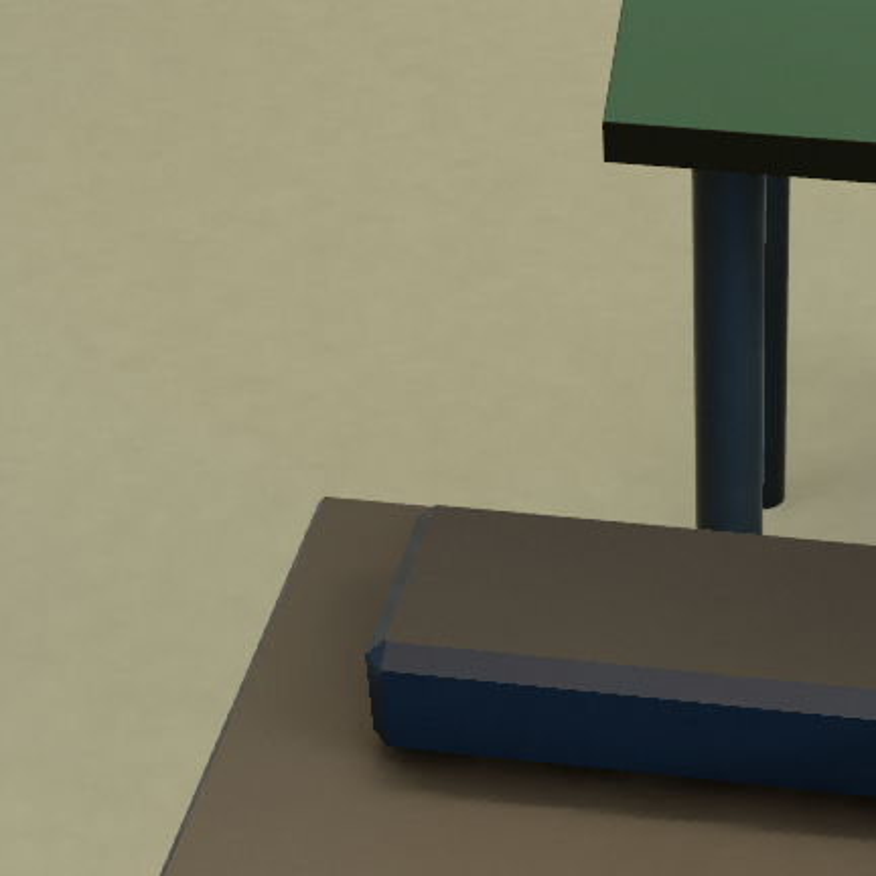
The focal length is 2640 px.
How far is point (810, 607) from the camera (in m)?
0.639
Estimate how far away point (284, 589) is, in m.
0.699
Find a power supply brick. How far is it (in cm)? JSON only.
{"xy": [536, 611], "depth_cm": 63.8}
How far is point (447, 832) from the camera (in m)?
0.628
